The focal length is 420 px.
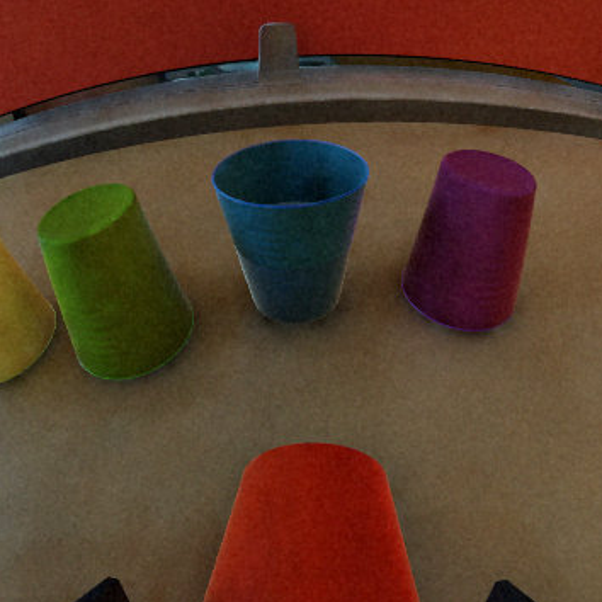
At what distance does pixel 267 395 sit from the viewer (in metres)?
0.202

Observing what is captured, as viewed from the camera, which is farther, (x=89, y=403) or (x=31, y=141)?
(x=31, y=141)

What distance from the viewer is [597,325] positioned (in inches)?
8.89

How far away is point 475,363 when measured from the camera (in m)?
0.211

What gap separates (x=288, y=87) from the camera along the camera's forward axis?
1.507 feet

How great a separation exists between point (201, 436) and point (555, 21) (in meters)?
0.643

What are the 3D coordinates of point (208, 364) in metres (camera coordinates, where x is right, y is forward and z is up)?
(-0.049, 0.217, -0.033)

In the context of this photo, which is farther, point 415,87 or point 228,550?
point 415,87

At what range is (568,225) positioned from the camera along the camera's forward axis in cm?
31.1

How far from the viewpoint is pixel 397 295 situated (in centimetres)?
25.1

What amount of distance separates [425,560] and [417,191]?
0.290m

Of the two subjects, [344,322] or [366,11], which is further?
[366,11]

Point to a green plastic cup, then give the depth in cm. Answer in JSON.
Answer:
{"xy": [118, 312], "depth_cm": 18.7}

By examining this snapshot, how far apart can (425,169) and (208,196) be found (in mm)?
204

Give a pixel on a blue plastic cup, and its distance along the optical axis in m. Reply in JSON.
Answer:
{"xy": [320, 187], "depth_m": 0.237}

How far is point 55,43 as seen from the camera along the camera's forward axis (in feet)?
1.270

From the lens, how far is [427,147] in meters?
0.419

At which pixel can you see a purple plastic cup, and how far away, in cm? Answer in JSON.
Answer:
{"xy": [478, 186], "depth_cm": 18.1}

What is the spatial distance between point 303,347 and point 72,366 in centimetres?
13.5

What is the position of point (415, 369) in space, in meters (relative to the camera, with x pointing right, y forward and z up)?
(0.059, 0.209, -0.035)
